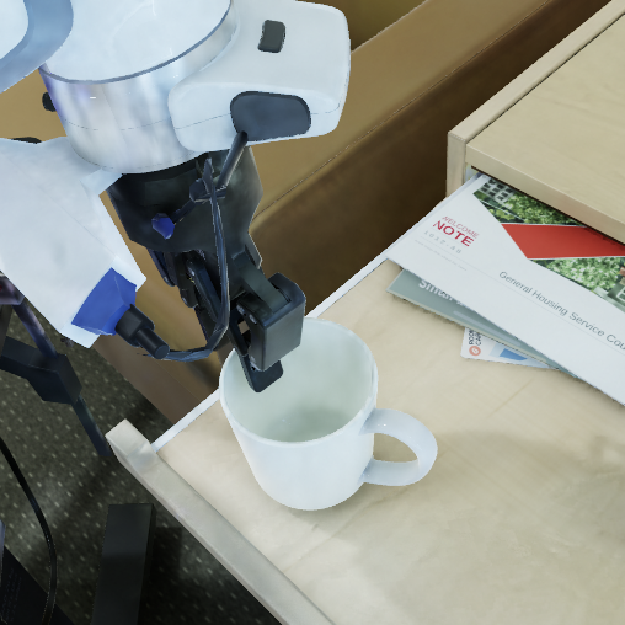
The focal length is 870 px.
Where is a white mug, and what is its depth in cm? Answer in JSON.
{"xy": [331, 399], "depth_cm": 58.0}
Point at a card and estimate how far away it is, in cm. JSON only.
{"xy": [475, 343], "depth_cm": 61.5}
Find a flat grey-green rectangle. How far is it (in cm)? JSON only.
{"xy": [474, 322], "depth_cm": 62.2}
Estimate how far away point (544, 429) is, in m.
0.570
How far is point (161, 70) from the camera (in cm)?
33.9
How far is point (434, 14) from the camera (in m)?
0.850
